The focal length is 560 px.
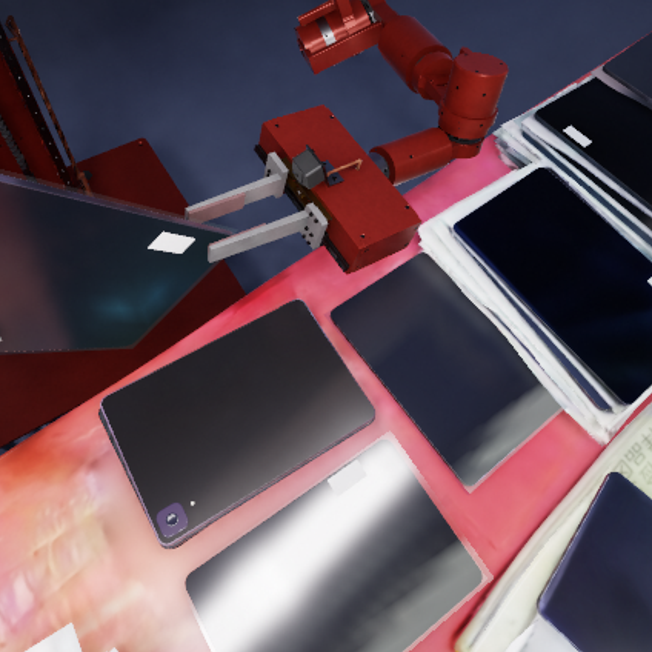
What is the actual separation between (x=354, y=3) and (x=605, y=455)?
624mm

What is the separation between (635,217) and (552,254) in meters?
0.130

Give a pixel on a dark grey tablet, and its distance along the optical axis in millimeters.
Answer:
(28, 294), 385 millimeters

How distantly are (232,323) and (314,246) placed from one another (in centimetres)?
20.8

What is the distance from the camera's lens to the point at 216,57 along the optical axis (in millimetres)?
1857

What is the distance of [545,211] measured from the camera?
71.4 centimetres

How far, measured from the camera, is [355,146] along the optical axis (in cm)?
52.0

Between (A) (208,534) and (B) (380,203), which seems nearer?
(B) (380,203)

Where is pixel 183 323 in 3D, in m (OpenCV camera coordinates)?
(-0.301, -0.015, 1.169)

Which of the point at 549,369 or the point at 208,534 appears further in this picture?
the point at 549,369

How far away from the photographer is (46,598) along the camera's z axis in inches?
21.28

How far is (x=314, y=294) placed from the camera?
0.694 metres

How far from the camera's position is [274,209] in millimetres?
1630

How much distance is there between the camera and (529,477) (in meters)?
0.637

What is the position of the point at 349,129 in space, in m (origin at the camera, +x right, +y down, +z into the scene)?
(0.077, -0.664, 1.788)

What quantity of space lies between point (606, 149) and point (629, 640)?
56.5 cm

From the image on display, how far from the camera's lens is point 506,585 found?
0.574 meters

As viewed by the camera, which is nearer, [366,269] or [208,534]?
[208,534]
